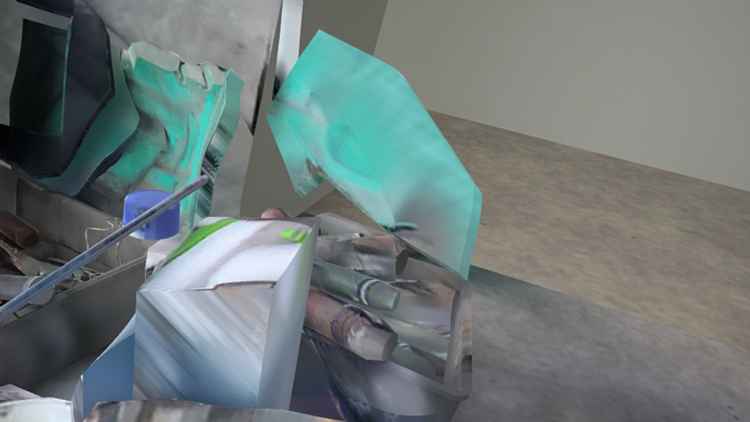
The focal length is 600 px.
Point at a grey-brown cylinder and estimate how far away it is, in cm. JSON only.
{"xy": [361, 339], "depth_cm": 49.7}
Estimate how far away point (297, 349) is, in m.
0.465
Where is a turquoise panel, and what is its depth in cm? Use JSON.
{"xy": [395, 160], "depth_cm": 66.0}
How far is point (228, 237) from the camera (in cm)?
40.2
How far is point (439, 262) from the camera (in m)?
0.637
